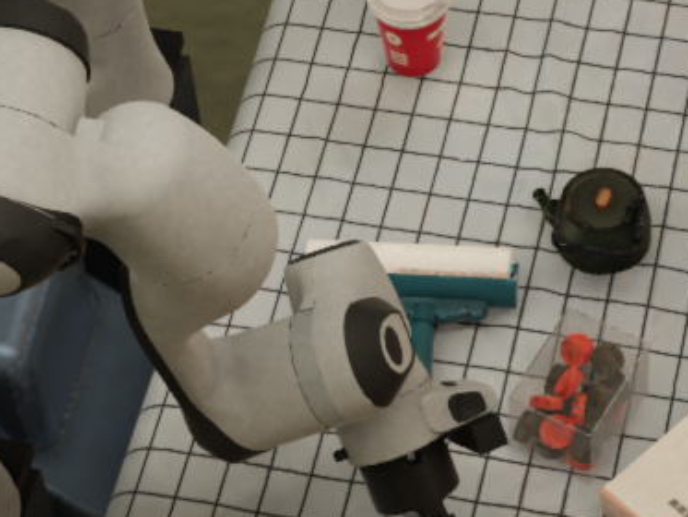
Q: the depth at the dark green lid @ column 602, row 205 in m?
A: around 2.49 m
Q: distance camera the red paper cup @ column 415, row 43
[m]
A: around 2.63 m
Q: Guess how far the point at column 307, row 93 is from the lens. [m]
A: around 2.67 m
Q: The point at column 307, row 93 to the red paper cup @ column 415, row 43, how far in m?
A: around 0.13 m
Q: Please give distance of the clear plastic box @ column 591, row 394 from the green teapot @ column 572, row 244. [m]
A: around 0.17 m
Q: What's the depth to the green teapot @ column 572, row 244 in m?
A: around 2.45 m
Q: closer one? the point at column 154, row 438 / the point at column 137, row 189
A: the point at column 137, row 189
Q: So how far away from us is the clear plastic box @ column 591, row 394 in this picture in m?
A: around 2.34 m
